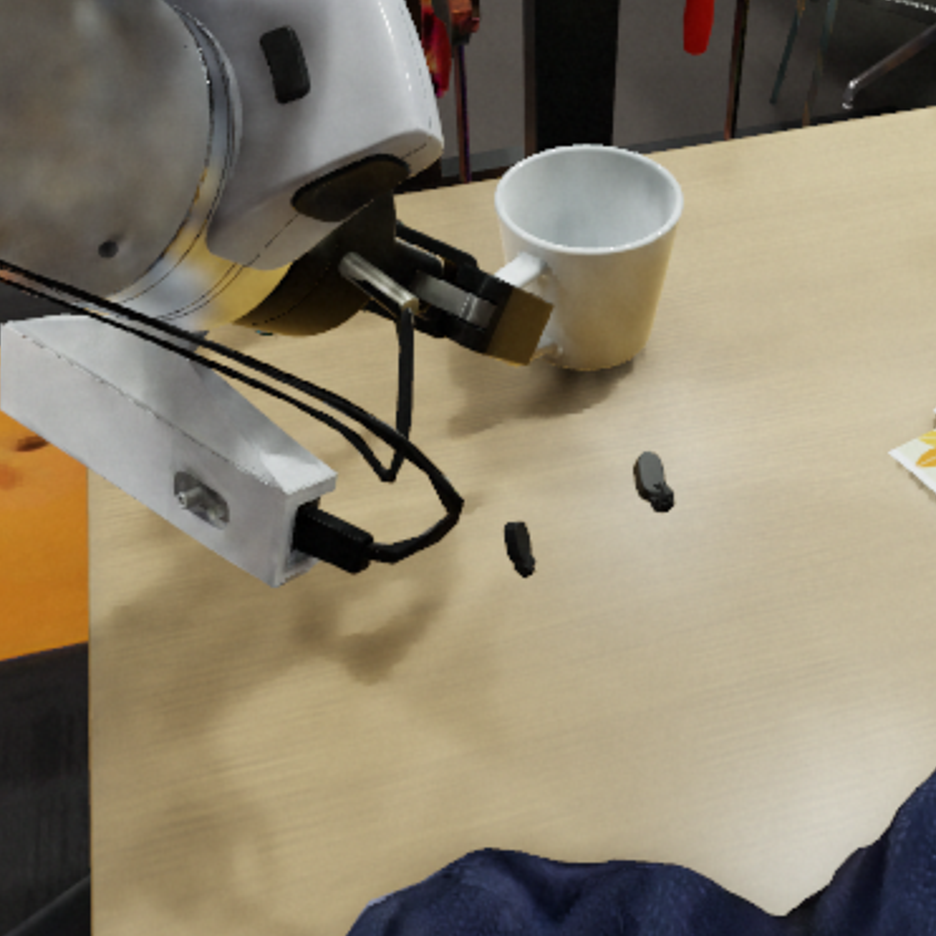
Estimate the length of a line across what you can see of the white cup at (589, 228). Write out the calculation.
True span ~ 11.9 cm
Endpoints: (589, 146), (589, 370)
Span in pixels = 370 - 146 = 224 px
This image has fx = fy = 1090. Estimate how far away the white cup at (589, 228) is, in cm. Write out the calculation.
Depth = focal length * true span / span in pixels = 1090 * 11.9 / 224 = 57.9 cm
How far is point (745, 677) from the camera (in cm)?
46.3
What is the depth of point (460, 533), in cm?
51.7
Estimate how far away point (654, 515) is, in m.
0.524
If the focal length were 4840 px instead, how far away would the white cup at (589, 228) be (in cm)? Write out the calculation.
Depth = focal length * true span / span in pixels = 4840 * 11.9 / 224 = 257.1 cm
